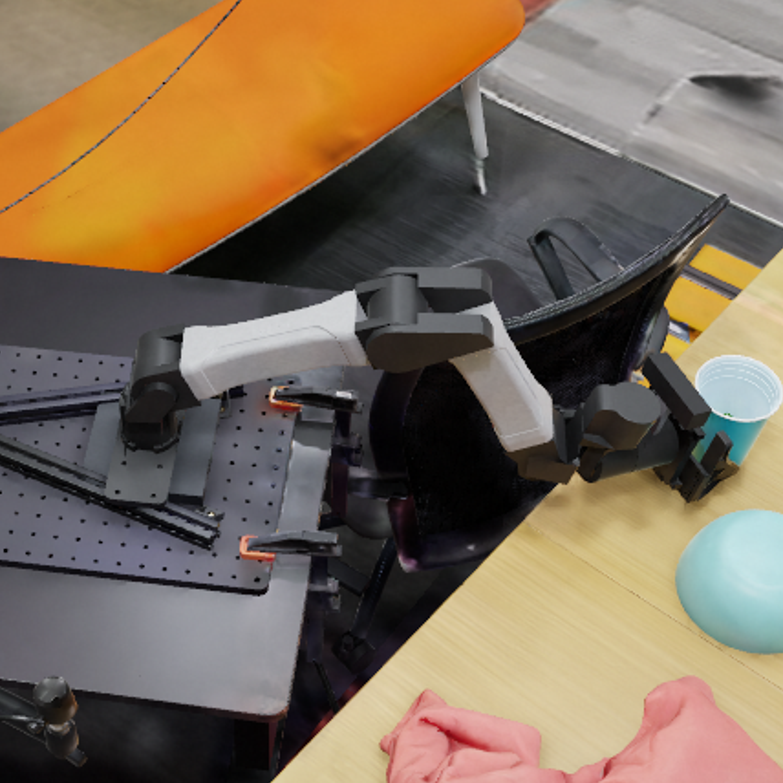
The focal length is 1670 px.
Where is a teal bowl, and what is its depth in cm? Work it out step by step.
Position in the image: (774, 599)
Opposite edges: (754, 509), (754, 652)
Size in pixels = 652 - 509 = 143 px
Physical size: about 15.8 cm
Depth = focal length * physical size / size in pixels = 1670 * 15.8 / 143 = 184.5 cm
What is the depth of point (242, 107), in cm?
291.4
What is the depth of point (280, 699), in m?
1.727
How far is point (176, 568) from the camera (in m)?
1.814
